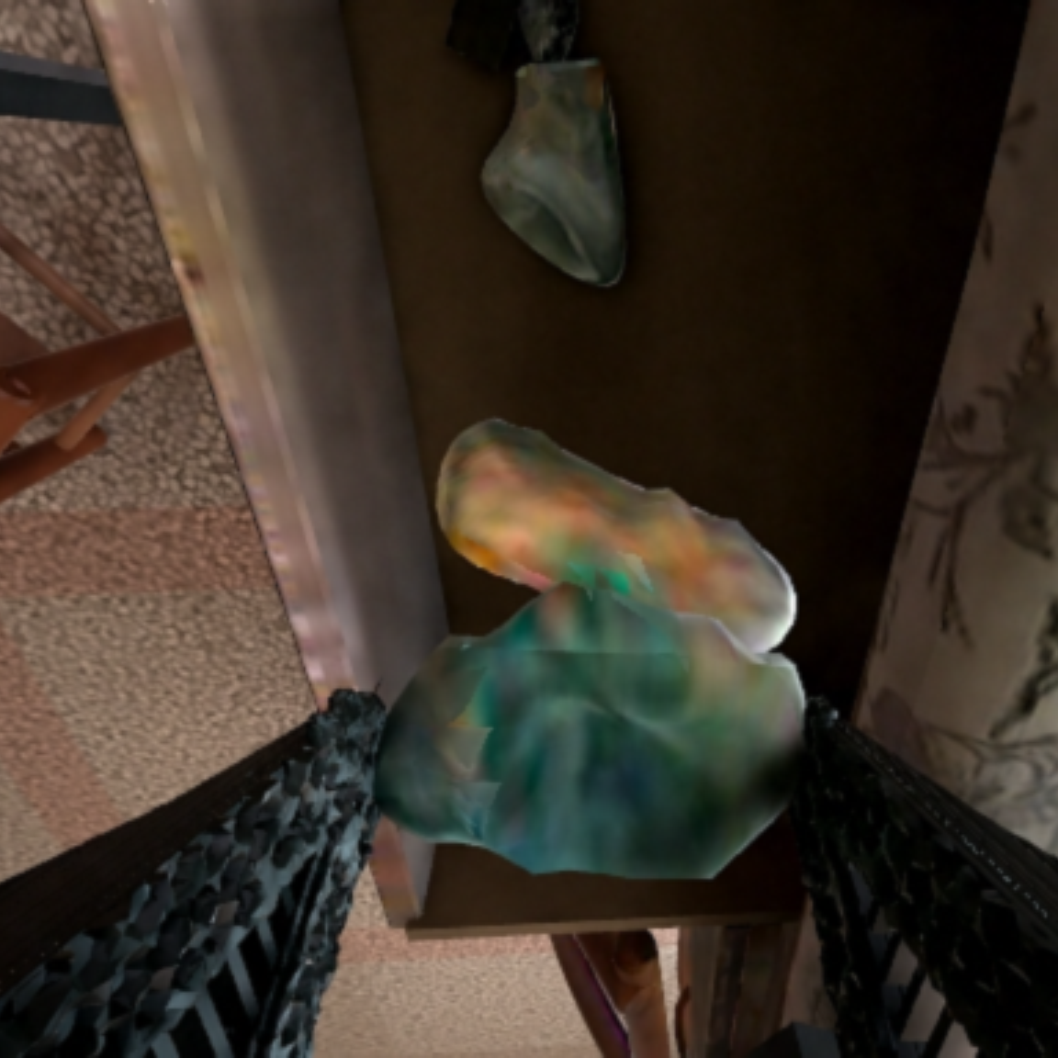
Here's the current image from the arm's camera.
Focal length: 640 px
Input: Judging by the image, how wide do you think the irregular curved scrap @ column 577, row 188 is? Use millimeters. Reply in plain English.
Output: The irregular curved scrap @ column 577, row 188 is roughly 59 mm across.
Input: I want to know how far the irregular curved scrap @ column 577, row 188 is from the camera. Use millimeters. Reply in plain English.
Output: Along the camera's viewing axis, the irregular curved scrap @ column 577, row 188 is 276 mm out.
